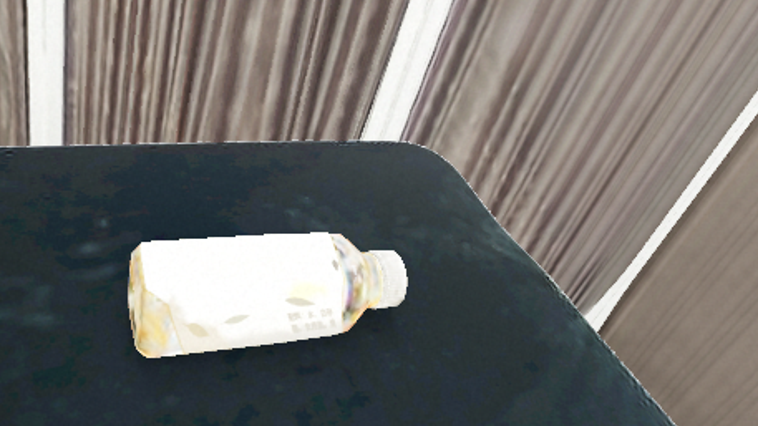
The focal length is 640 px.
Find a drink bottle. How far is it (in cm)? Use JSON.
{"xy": [325, 289], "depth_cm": 40.7}
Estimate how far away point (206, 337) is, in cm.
38.8
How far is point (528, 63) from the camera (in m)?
0.889
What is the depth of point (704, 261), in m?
1.085
